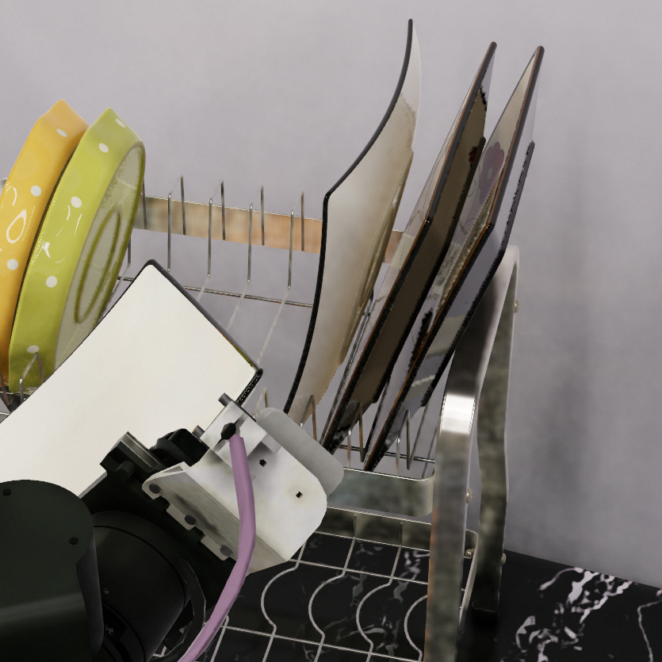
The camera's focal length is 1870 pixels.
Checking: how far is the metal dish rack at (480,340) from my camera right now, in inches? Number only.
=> 44.2
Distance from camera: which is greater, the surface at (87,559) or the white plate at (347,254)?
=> white plate at (347,254)
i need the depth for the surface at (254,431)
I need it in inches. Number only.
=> 28.6
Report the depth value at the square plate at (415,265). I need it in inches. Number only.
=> 40.8
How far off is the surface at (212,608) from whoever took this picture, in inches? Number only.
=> 60.1
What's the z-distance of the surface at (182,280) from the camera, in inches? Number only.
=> 61.0
